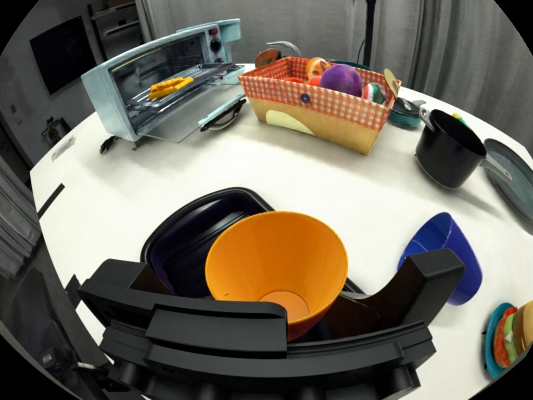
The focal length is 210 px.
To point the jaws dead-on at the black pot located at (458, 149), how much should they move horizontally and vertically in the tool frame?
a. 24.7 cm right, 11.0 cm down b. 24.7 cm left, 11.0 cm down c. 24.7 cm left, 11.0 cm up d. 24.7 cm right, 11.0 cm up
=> d
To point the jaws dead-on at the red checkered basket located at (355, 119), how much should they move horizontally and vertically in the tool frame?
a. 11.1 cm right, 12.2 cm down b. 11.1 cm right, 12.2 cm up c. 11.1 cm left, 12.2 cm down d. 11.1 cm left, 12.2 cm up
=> b
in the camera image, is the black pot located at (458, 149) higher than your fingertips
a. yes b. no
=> a
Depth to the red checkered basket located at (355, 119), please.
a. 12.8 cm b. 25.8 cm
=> b
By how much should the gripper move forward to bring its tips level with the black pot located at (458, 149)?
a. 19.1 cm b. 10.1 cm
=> b
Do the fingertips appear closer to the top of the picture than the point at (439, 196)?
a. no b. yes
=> a
